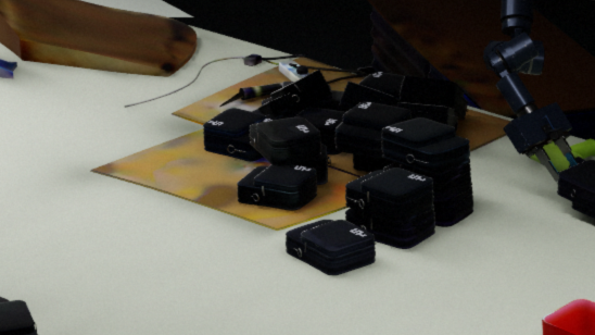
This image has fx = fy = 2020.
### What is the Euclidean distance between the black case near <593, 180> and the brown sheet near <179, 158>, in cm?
106

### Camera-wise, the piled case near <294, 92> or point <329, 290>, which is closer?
point <329, 290>

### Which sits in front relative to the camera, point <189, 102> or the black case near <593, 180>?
black case near <593, 180>

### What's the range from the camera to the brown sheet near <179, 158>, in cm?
505

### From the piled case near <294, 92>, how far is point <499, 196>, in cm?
63

